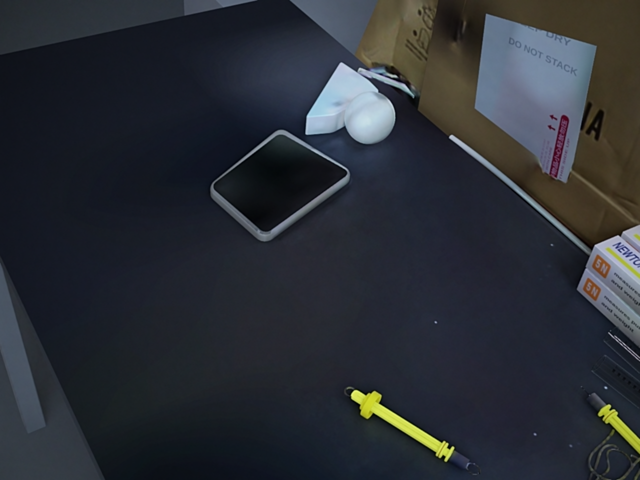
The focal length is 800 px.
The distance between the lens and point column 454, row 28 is 920 millimeters.
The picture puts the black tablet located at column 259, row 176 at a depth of 870 millimeters.
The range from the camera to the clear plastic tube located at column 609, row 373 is 701 millimeters.
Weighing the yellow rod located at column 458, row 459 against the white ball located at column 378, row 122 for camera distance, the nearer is the yellow rod.
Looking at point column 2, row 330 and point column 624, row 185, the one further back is point column 2, row 330.
